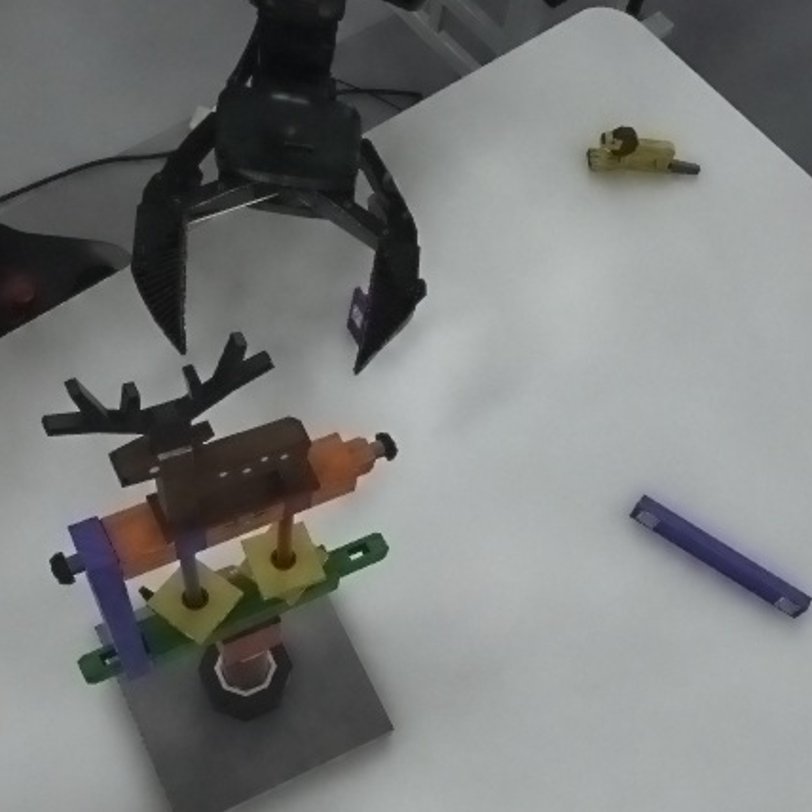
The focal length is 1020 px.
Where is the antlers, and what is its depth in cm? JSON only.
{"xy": [169, 429], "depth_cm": 29.0}
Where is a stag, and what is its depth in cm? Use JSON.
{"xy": [221, 492], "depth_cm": 35.1}
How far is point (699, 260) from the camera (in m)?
0.784
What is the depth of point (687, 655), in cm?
65.4
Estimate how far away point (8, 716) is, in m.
0.550
